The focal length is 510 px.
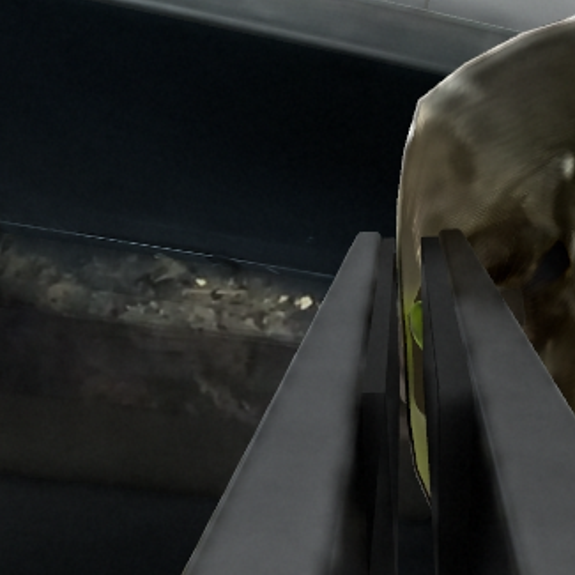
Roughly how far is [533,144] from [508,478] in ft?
0.27

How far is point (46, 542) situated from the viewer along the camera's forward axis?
23.9 centimetres

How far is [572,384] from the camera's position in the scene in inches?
4.42

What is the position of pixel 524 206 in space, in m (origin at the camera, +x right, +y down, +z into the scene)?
(0.066, -0.023, 0.136)

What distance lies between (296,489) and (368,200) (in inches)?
8.55

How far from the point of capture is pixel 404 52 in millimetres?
162

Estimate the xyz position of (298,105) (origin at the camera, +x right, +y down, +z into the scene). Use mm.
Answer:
(6, -63, 194)

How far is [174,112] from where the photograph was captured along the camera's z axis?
0.710 feet

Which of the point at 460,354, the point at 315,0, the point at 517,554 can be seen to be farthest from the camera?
the point at 315,0

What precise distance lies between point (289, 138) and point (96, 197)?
0.418 ft

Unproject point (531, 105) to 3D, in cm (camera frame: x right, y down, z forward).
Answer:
(4.0, -2.9, 8.1)

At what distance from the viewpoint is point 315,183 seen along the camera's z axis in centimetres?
23.6

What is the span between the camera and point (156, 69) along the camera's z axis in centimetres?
19.8

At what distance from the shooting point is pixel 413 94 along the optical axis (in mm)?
174

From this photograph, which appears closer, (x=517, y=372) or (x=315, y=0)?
(x=517, y=372)

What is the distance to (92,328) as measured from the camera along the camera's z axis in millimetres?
346

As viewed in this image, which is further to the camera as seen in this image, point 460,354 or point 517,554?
point 460,354

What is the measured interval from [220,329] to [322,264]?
0.08 metres

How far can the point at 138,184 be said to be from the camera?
0.900 ft

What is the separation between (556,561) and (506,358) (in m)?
0.02

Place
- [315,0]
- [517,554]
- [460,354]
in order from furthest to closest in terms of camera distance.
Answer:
[315,0] → [460,354] → [517,554]

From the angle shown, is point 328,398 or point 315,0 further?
point 315,0

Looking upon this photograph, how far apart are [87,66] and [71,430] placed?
0.702ft
